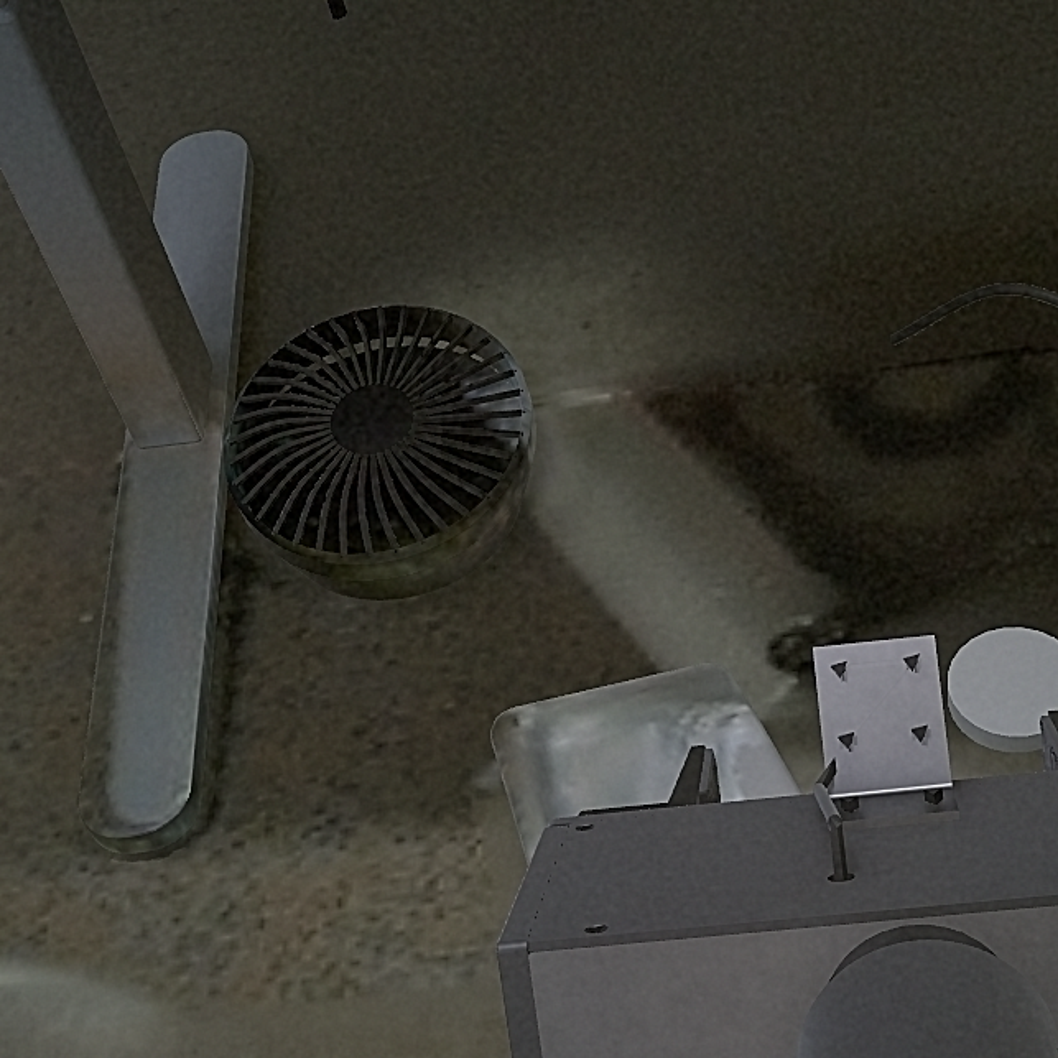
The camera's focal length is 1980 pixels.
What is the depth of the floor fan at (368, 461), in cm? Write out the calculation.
True size ≈ 20.6 cm
Edges: (247, 522), (525, 383)
Size in pixels = √((525 - 247)² + (522 - 383)²) = 311 px
Distance from the camera = focal length · true size / size in pixels = 1980 · 20.6 / 311 = 131.2 cm
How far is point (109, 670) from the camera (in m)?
1.28
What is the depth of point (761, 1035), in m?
0.38
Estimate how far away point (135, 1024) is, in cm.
115.5
